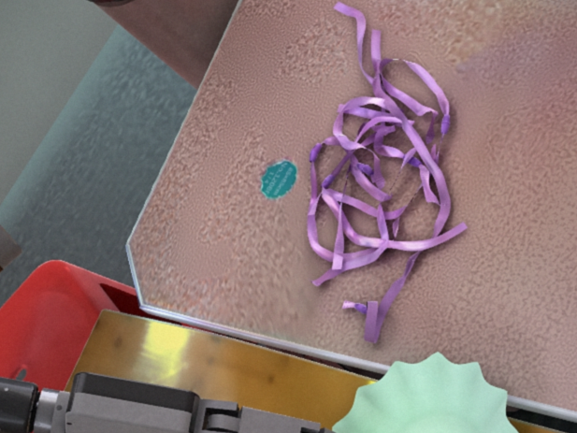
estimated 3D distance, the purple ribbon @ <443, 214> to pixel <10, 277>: 1.68 metres.
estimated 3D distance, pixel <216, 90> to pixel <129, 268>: 1.11 metres.
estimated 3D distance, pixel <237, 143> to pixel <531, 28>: 0.37 metres.
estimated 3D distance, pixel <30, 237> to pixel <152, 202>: 1.34 metres.
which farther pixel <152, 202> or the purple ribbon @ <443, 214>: Pixel <152, 202>.
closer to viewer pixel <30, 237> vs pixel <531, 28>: Pixel <531, 28>.
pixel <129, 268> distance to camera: 2.91 metres.
